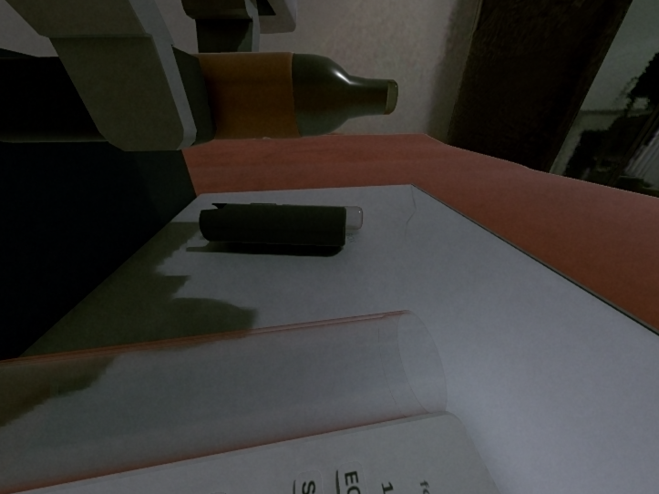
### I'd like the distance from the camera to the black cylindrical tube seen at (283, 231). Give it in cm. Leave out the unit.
12.8

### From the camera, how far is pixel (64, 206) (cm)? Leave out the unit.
10.6

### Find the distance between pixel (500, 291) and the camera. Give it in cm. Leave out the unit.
10.3

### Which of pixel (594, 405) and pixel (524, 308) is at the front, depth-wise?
pixel (594, 405)

